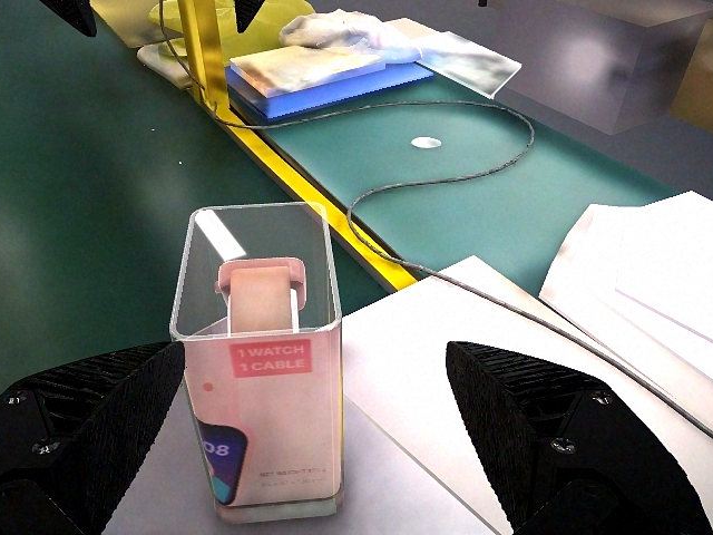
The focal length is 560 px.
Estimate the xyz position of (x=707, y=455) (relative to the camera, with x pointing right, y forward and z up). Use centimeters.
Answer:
(25.8, 42.1, -13.8)

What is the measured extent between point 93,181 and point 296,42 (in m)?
0.488

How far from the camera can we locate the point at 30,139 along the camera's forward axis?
83.7 centimetres

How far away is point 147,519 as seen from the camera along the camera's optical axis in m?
0.275

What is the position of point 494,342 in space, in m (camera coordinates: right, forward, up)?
(0.123, 0.504, -0.068)

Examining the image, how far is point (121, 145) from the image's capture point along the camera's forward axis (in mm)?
826

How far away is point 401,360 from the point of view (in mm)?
487

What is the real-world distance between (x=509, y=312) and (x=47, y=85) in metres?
0.934

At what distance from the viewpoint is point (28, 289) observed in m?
0.580

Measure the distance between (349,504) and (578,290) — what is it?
1.203 feet

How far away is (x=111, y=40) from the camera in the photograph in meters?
1.187

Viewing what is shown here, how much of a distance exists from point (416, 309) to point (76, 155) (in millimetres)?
578

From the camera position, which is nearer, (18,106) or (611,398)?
(611,398)

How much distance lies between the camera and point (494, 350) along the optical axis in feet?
0.531

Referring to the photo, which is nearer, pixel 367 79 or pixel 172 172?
pixel 172 172

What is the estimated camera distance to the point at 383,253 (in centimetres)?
59.9

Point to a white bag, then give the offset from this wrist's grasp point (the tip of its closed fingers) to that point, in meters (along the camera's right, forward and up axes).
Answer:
[392, 49], offset (0.079, 0.813, 0.417)

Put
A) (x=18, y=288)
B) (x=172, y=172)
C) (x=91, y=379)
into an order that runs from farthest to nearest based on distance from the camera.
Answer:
(x=172, y=172) → (x=18, y=288) → (x=91, y=379)
